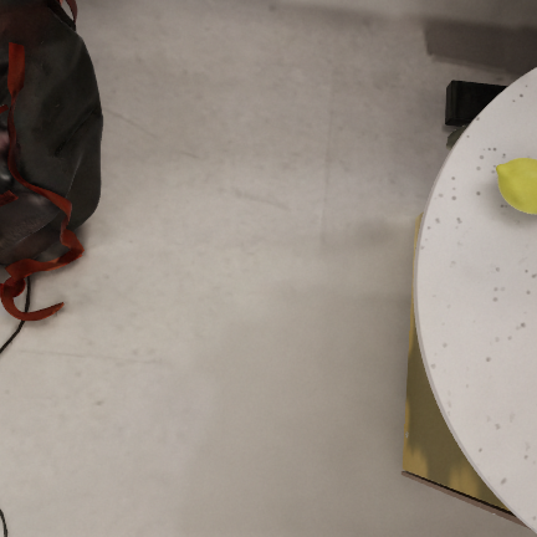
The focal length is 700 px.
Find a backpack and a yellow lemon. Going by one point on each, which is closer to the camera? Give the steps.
Backpack: pixel (10, 184), depth ≈ 88.0 cm
Yellow lemon: pixel (527, 190), depth ≈ 50.5 cm
Comparison: 50.5 < 88.0
Closer to the camera: yellow lemon
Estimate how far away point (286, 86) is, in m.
1.15
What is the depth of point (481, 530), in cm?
104.0
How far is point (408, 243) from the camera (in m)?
1.11
